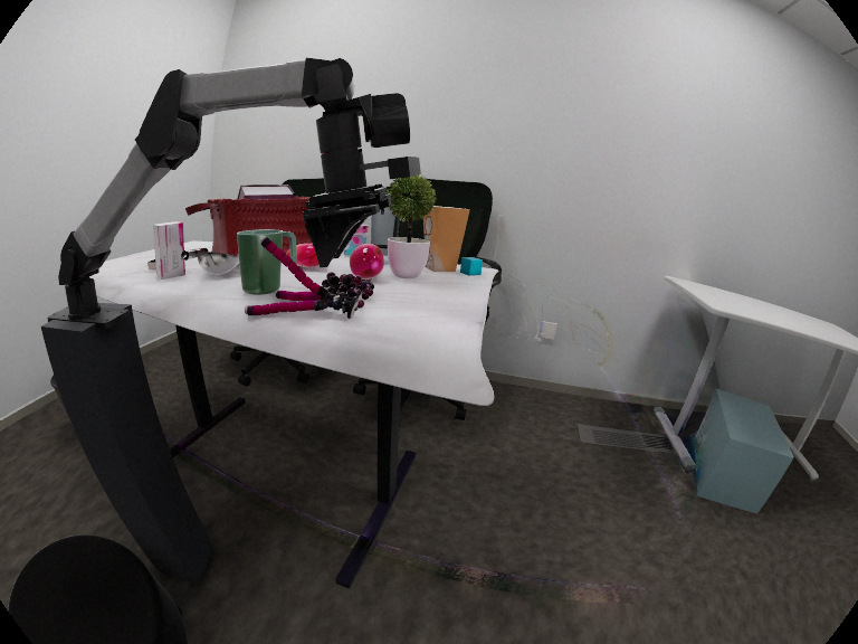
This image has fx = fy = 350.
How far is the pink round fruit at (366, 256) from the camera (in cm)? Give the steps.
Real span ≈ 7.5 cm
Opposite edges: (366, 243), (366, 279)
Span in pixels = 279 - 243 = 36 px
Distance = focal length × real span / span in pixels = 350 × 7.5 / 36 = 72.9 cm
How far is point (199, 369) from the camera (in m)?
1.14
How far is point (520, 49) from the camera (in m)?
1.31
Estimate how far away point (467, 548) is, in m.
0.87
